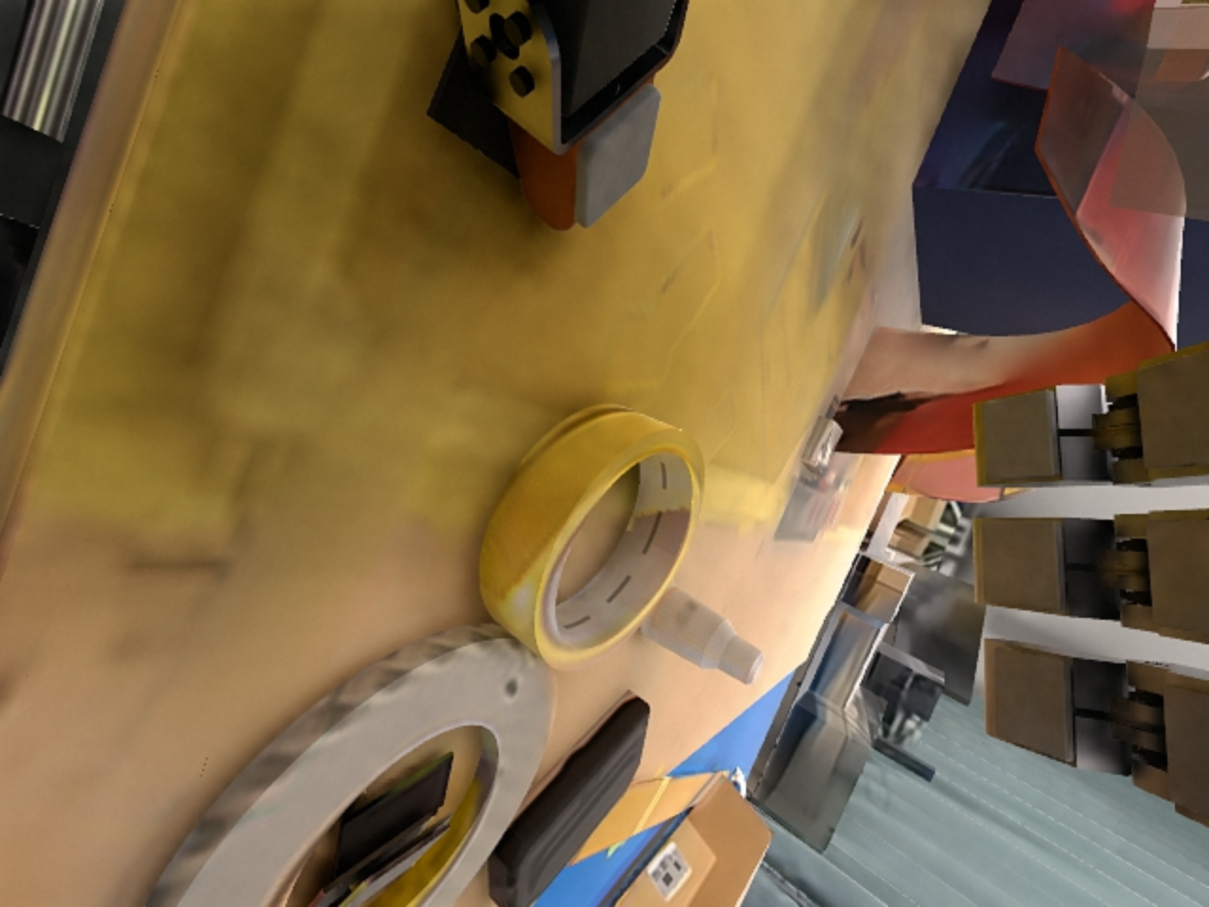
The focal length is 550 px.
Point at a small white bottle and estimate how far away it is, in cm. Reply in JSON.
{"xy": [686, 622], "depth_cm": 27.5}
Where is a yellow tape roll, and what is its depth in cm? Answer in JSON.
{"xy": [597, 446], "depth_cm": 16.1}
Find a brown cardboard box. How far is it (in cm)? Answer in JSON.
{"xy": [694, 858], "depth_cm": 57.8}
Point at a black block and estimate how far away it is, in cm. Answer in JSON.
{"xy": [609, 752], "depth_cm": 27.4}
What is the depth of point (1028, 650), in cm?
16.2
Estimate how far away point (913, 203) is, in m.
0.414
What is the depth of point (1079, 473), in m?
0.159
